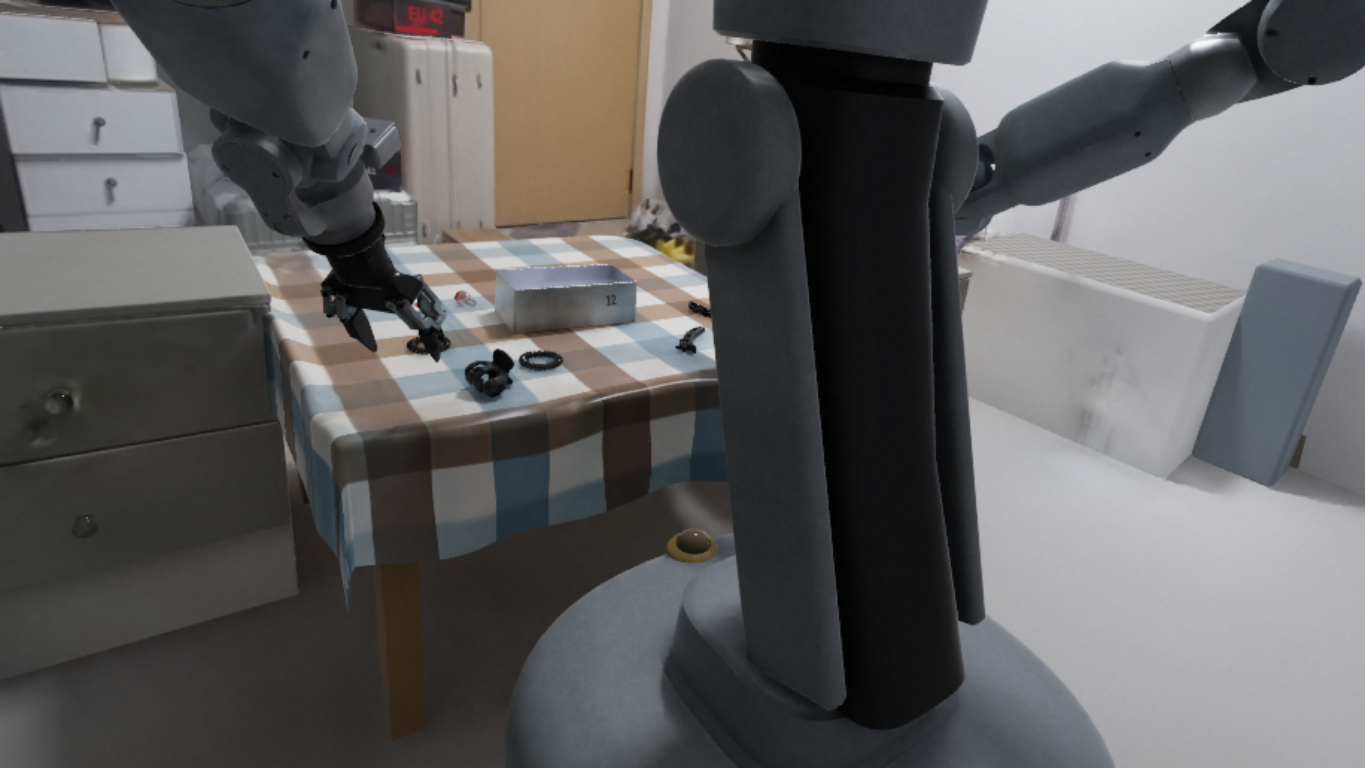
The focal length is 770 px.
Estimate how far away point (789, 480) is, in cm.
60.4
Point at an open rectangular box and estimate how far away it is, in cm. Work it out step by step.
Pixel: (535, 294)
Opposite edges: (495, 302), (636, 294)
Size in pixels = √((636 − 495)² + (302 − 294)²) = 141 px
Physical size ≈ 20.5 cm
Depth = focal length × physical size ÷ size in pixels = 770 × 20.5 ÷ 141 = 112.0 cm
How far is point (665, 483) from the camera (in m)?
1.02
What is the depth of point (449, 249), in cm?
142.6
